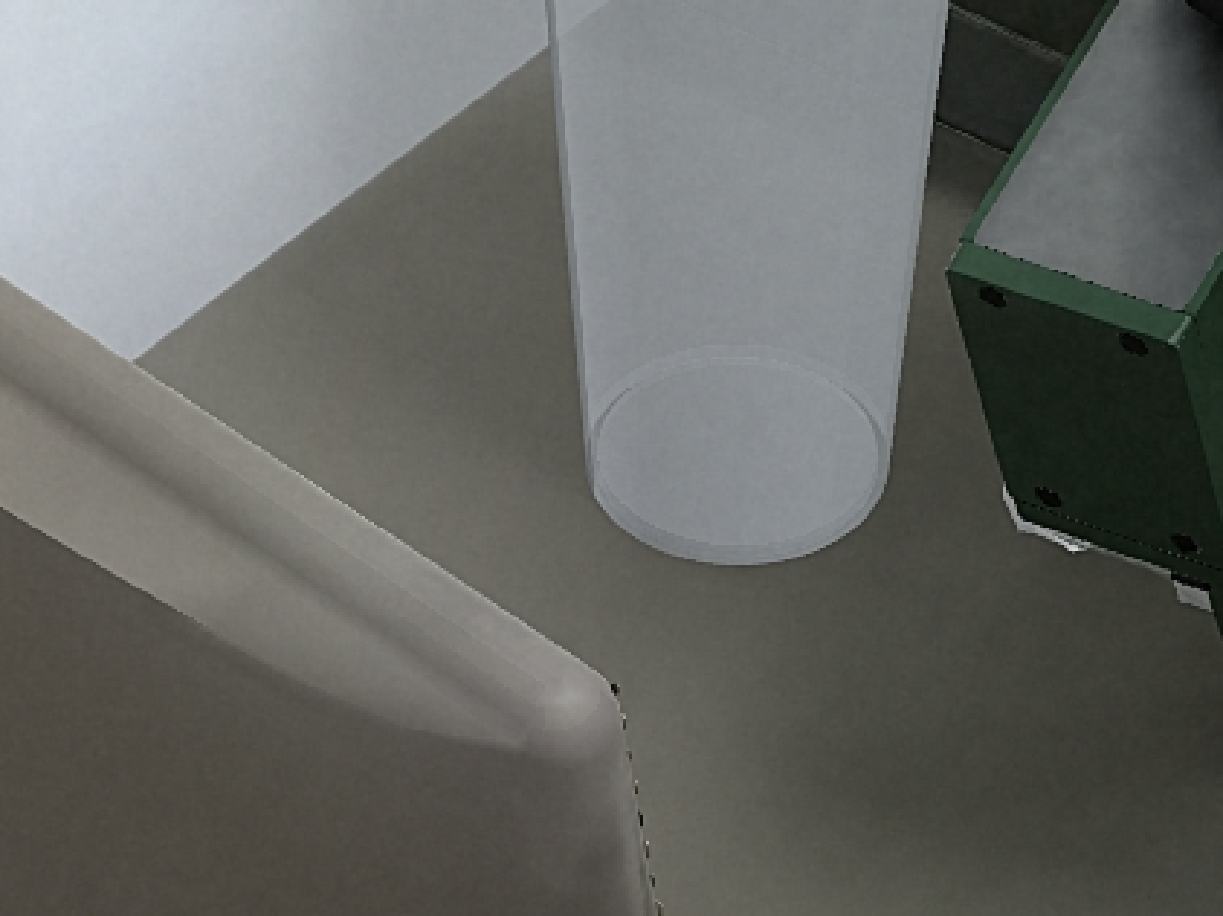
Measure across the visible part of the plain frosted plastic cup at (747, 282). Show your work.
True size ~ 5.9 cm
Opposite edges: (571, 282), (912, 282)
Apparent size = 912 - 571 = 341 px
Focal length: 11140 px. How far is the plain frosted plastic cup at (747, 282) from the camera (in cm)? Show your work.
Distance = focal length * true size / apparent size = 11140 * 5.9 / 341 = 192.7 cm
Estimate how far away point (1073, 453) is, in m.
1.808
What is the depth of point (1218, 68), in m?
1.790
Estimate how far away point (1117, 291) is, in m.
1.770
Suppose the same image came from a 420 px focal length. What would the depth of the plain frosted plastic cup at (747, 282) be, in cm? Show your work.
Distance = focal length * true size / apparent size = 420 * 5.9 / 341 = 7.3 cm
